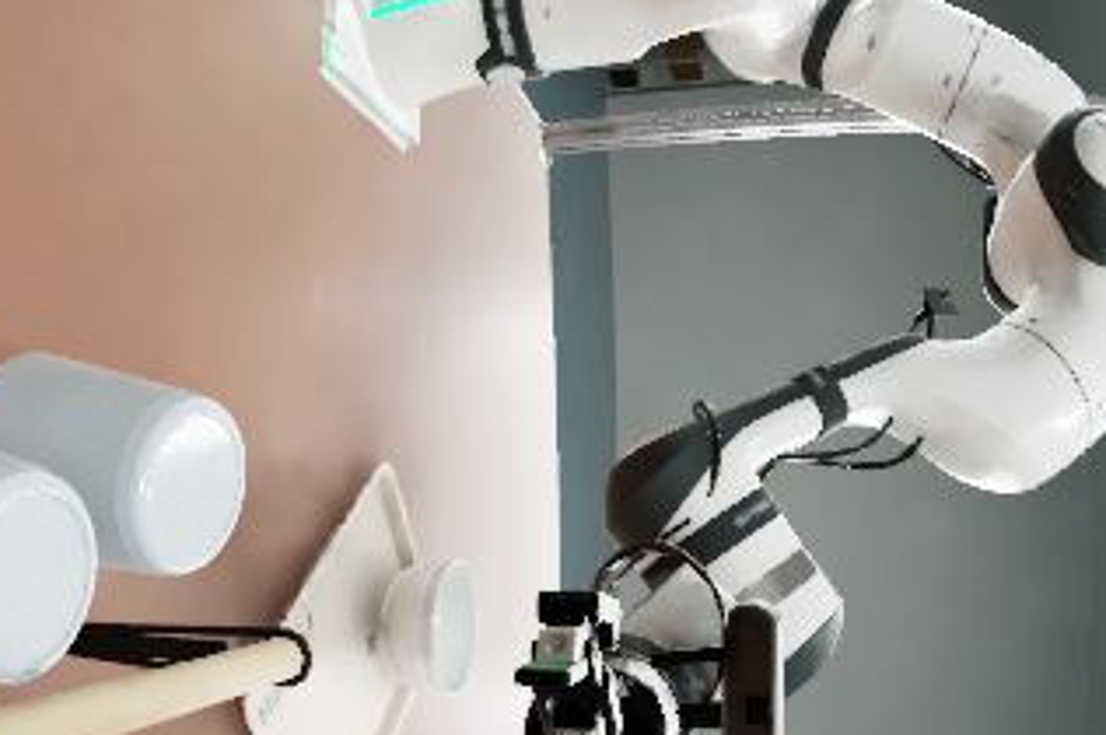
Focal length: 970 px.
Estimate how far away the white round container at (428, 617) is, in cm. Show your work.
True size ≈ 11.4 cm
Edges: (428, 560), (428, 695)
Size in pixels = 695 - 560 = 135 px
Distance from the camera = focal length · true size / size in pixels = 970 · 11.4 / 135 = 81.9 cm
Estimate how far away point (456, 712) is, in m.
1.019
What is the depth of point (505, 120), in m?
1.255
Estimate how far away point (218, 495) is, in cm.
31.0
